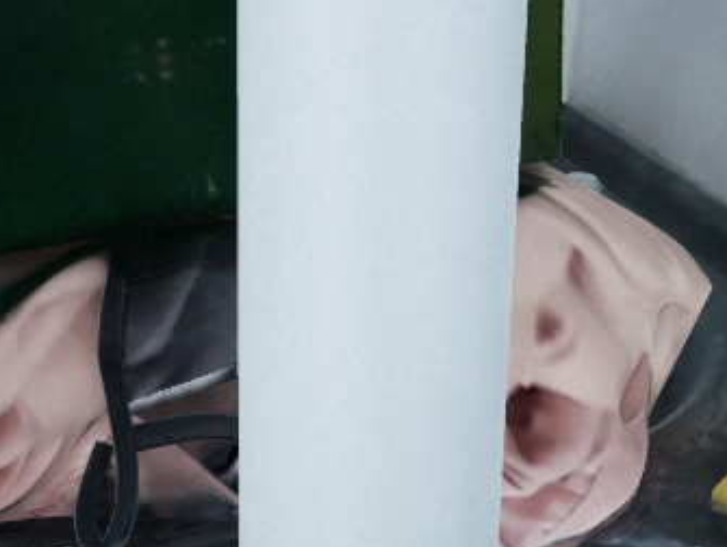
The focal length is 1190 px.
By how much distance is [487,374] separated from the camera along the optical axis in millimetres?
77

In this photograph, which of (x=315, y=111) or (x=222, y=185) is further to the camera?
(x=222, y=185)

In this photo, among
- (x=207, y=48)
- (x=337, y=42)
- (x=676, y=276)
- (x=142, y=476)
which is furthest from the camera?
(x=676, y=276)

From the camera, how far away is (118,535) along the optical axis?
1.143ft

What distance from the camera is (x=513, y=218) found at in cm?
7.8

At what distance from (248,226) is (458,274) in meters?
0.014

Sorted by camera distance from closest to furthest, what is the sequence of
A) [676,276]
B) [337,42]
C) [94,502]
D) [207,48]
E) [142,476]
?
[337,42] < [94,502] < [207,48] < [142,476] < [676,276]

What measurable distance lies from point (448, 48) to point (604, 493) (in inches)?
15.41

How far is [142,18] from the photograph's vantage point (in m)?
0.371

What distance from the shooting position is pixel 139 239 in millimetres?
402

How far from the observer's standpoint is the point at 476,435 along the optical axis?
0.253 ft

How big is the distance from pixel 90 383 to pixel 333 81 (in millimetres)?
339

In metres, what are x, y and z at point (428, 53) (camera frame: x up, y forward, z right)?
(0.013, 0.071, 0.004)

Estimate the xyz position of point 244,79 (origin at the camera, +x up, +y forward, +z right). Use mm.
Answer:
(12, 76, -8)

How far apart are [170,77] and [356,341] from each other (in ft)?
1.057

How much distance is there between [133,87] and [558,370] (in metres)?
0.186

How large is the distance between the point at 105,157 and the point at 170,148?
2.2 centimetres

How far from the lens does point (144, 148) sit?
39.0 centimetres

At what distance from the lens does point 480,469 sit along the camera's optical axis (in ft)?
0.256

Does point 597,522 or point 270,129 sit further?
point 597,522

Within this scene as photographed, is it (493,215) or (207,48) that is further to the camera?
(207,48)

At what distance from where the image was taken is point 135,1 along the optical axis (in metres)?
0.368

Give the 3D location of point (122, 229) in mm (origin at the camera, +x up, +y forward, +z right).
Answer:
(15, 400, -82)
